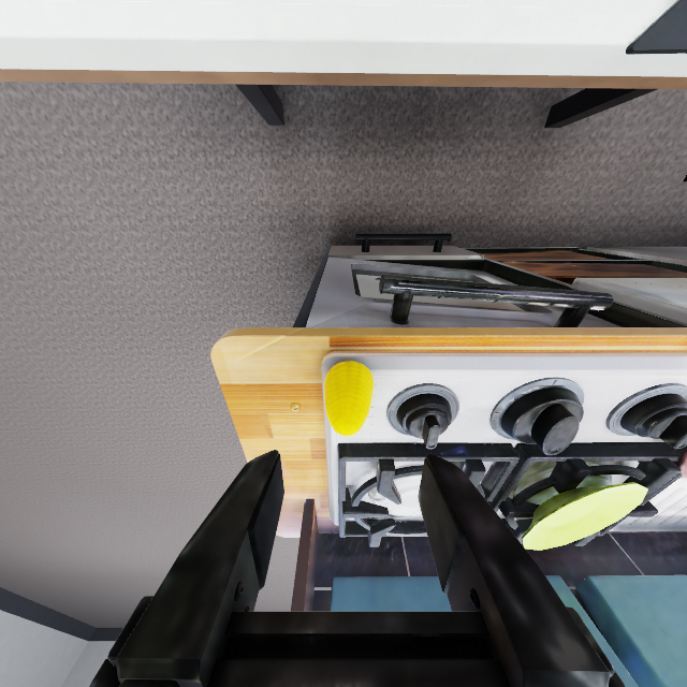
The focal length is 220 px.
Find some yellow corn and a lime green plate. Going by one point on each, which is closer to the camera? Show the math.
Yellow corn: pixel (345, 419), depth ≈ 10.8 cm
Lime green plate: pixel (617, 499), depth ≈ 17.5 cm
Depths: 10.8 < 17.5
Closer: yellow corn
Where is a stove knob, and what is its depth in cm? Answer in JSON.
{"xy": [552, 428], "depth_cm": 13.5}
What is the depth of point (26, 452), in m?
1.042
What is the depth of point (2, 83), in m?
0.451
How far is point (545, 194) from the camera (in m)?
0.548
